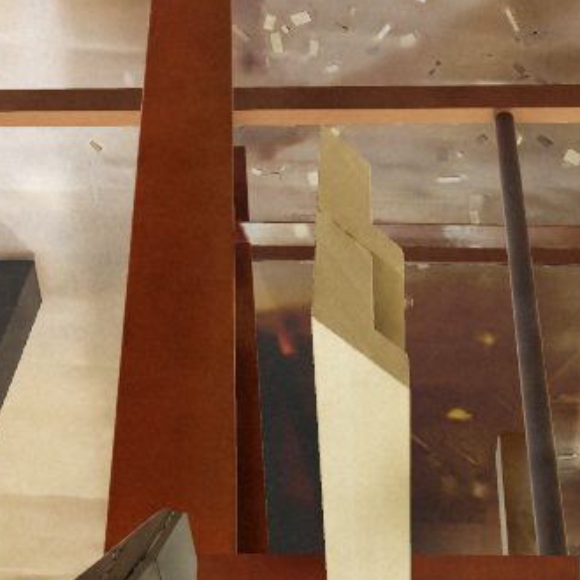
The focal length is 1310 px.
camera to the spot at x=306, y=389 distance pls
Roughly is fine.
The distance from the camera to the spot at x=306, y=389 comes out to 5 ft.
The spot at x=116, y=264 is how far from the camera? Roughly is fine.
Seen from the camera, the spot at x=116, y=264 lies at a depth of 4 ft.
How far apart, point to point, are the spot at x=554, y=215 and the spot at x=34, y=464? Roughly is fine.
The estimated distance from the spot at x=34, y=464 to the spot at x=554, y=215 is 2 ft.
